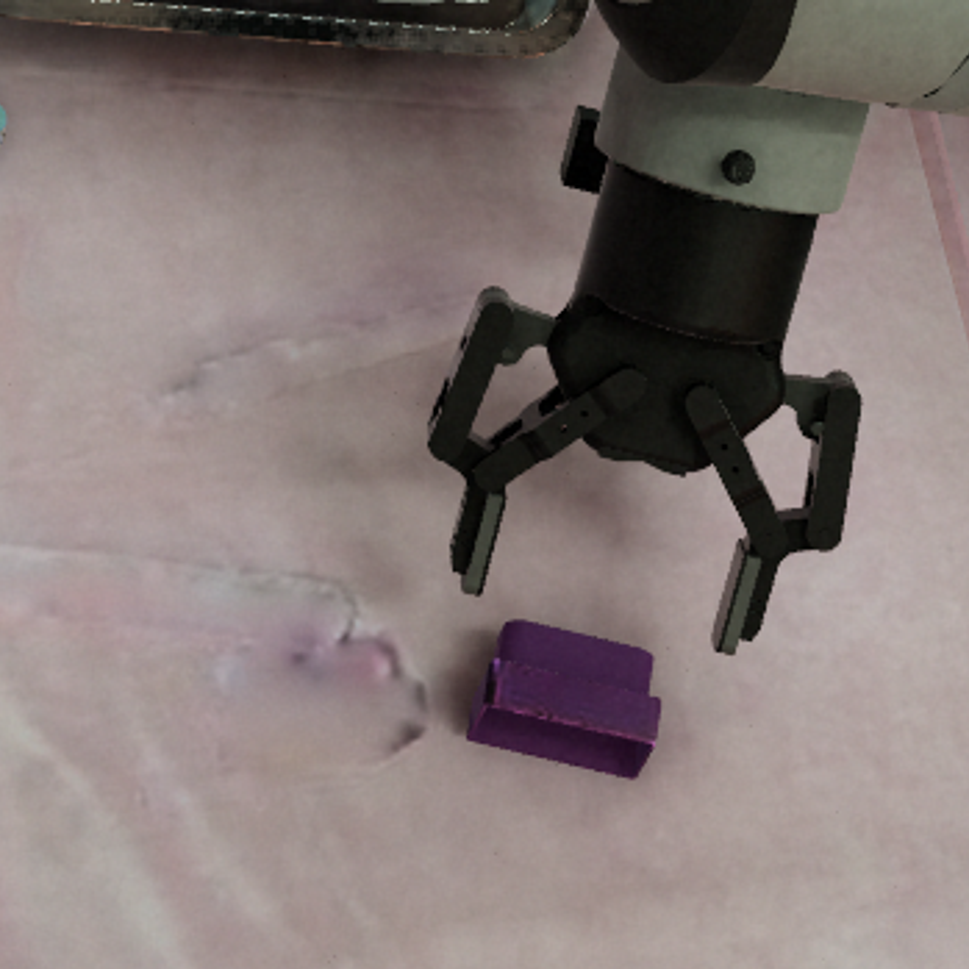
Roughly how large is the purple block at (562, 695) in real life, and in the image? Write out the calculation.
Real size ~ 6.5 cm
Endpoints: (483, 677), (660, 719)
Apparent size = sqrt((660 - 483)**2 + (719 - 677)**2) = 182 px
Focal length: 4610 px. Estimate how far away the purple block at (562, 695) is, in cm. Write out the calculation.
Depth = focal length * real size / apparent size = 4610 * 6.5 / 182 = 164.6 cm
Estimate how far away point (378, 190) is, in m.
1.732
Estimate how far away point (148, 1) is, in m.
1.740
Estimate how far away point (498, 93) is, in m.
1.762
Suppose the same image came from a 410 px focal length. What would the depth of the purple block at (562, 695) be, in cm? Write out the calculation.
Depth = focal length * real size / apparent size = 410 * 6.5 / 182 = 14.6 cm
